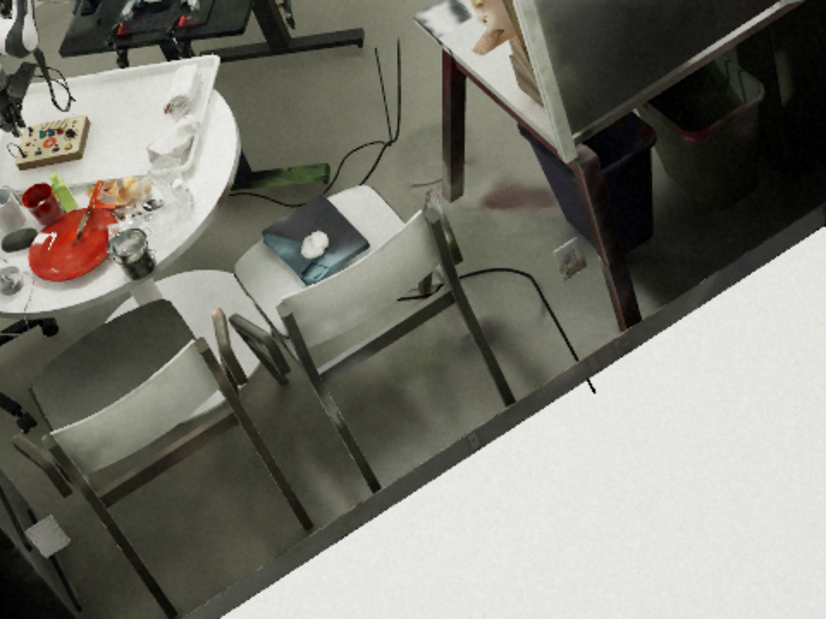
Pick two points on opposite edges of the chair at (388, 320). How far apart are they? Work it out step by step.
Physical size ~ 45.8 cm
Edge pixels: (304, 374), (457, 277)
Size in pixels = sqrt((457 - 304)**2 + (374 - 277)**2) = 181 px
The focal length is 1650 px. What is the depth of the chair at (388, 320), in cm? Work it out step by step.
Distance from the camera = focal length * physical size / size in pixels = 1650 * 45.8 / 181 = 417.5 cm
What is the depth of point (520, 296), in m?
4.699
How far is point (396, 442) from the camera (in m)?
4.510
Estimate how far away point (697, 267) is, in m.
4.552
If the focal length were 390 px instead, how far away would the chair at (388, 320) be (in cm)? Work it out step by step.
Distance from the camera = focal length * physical size / size in pixels = 390 * 45.8 / 181 = 98.7 cm
